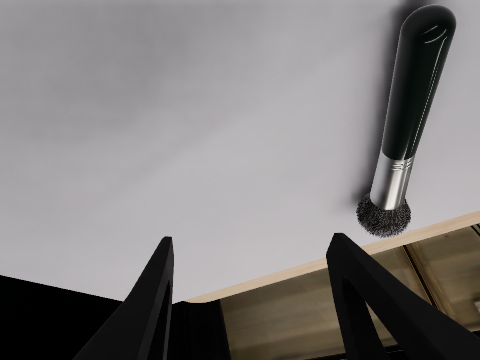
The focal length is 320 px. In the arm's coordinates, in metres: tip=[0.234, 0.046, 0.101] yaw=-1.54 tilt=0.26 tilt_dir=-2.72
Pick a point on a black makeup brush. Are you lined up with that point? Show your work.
Black makeup brush: pixel (417, 85)
Going straight down, the gripper lands at: (226, 120)
Gap right in the image ≈ 0.075 m
Gap up in the image ≈ 0.029 m
Image right, in the arm's axes = (cos(yaw), sin(yaw)) = (cos(-1.54), sin(-1.54)) = (0.031, -1.000)
Image up, in the arm's axes = (-sin(yaw), cos(yaw)) = (1.000, 0.031)
Move = gap right * image right + gap up * image up = 0.075 * (0.031, -1.000) + 0.029 * (1.000, 0.031) = (0.031, -0.074) m
Target = tip + move = (0.234, 0.046) + (0.031, -0.074) = (0.265, -0.028) m
Length of the move = sqrt(0.031^2 + (-0.074)^2) = 0.080 m
Lined up (within 0.02 m)? 0.080 >= 0.02, so no
